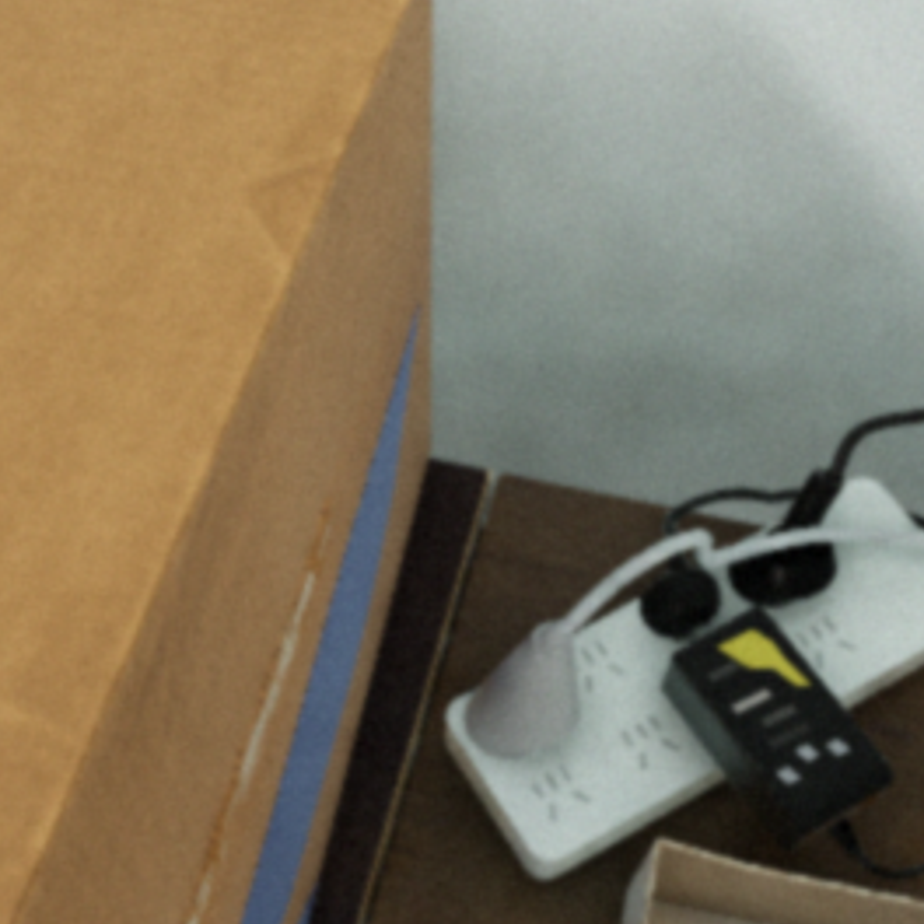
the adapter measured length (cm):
9.1
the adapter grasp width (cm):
5.0
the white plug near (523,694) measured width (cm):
3.7
